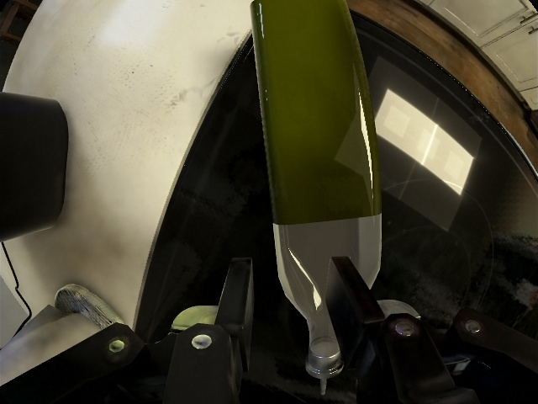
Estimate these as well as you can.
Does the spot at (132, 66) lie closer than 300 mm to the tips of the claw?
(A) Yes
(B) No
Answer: A
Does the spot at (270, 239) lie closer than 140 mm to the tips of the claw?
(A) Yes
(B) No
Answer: A
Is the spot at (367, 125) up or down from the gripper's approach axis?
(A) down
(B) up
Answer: B
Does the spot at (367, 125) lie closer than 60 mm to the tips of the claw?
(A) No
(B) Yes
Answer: A
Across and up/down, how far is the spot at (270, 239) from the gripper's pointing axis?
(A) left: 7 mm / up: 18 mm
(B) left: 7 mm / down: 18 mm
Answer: B
